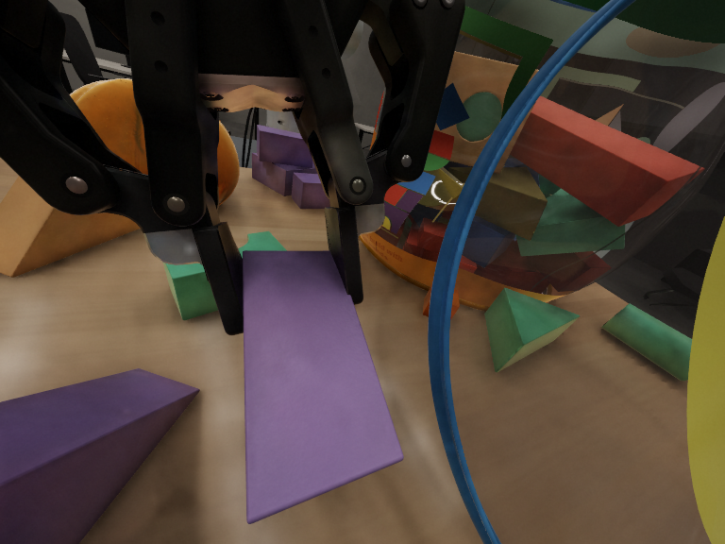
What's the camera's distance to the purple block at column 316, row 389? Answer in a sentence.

The range from the camera to the purple block at column 316, row 389 is 2.7 in.

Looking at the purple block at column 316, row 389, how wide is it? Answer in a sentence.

The width of the purple block at column 316, row 389 is 1.5 in.

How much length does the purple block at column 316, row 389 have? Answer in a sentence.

Along its longest axis, the purple block at column 316, row 389 measures 2.9 in.

